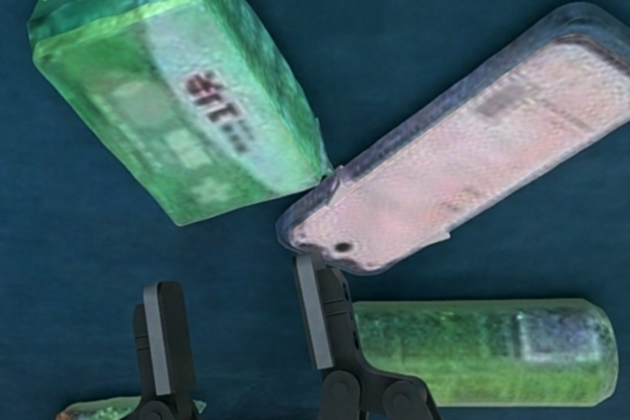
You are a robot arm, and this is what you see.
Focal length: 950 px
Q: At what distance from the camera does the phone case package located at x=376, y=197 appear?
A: around 429 millimetres
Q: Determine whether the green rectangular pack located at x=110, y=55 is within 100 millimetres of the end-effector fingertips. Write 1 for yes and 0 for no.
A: 0
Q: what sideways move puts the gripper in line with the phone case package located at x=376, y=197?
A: right 66 millimetres
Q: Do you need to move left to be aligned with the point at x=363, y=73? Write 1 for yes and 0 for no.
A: 0
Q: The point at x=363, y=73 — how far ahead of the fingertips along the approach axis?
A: around 256 millimetres
